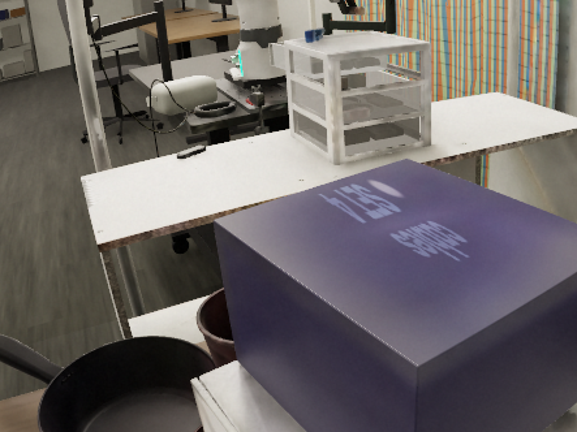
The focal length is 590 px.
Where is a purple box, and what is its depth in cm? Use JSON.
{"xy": [408, 350], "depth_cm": 22.4}
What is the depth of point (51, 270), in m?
2.41
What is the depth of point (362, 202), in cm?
34.9
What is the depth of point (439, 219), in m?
0.32
